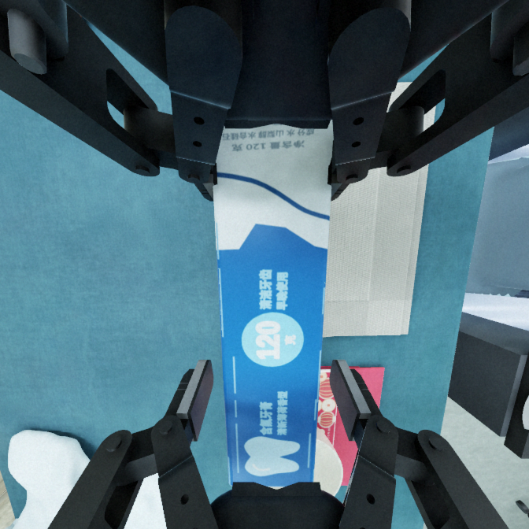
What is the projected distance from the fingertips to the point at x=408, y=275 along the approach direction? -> 15 centimeters.
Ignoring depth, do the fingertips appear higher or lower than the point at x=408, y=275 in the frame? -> Lower.
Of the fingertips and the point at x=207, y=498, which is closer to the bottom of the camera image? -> The point at x=207, y=498.
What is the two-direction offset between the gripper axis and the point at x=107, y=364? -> Left by 23 centimeters and down by 12 centimeters.
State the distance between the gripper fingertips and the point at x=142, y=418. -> 30 centimeters.
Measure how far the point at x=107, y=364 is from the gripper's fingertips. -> 29 centimeters.
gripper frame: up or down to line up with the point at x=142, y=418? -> Down.
